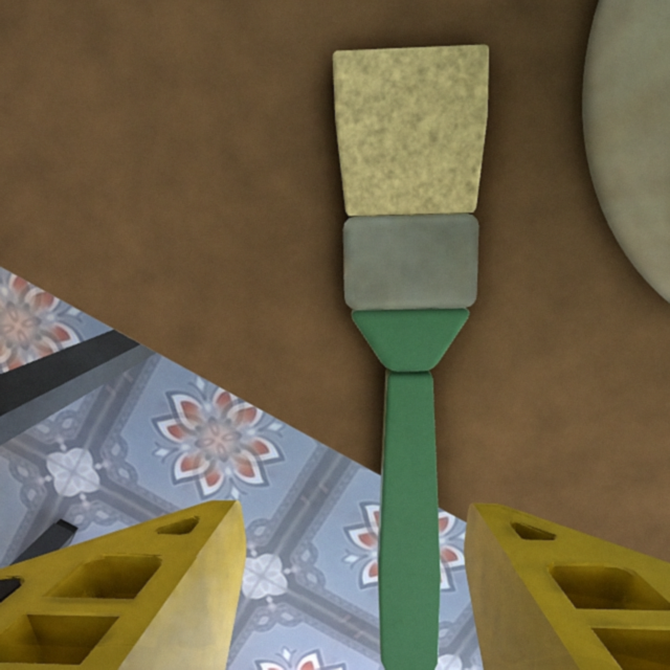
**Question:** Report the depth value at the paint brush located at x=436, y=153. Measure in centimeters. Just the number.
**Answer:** 14.7

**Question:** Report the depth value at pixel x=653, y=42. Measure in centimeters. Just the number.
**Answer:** 10.7

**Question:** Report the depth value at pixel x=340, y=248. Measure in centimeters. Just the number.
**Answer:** 16.5

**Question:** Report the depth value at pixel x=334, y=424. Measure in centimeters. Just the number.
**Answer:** 17.7

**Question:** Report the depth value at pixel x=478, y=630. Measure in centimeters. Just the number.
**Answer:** 8.5

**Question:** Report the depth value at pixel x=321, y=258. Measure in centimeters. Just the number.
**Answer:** 16.6

